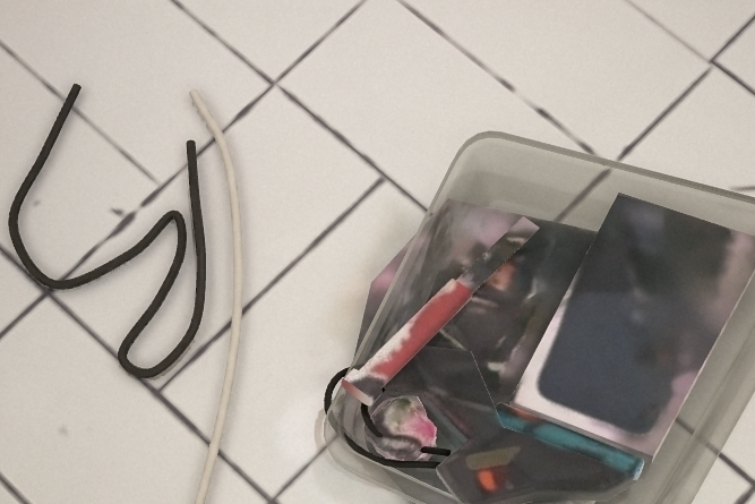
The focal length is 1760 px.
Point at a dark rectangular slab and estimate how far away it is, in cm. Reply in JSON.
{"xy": [610, 317], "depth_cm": 103.4}
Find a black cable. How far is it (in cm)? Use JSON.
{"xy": [157, 299], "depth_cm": 108.5}
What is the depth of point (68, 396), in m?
1.071
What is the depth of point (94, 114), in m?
1.143
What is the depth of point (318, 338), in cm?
107.6
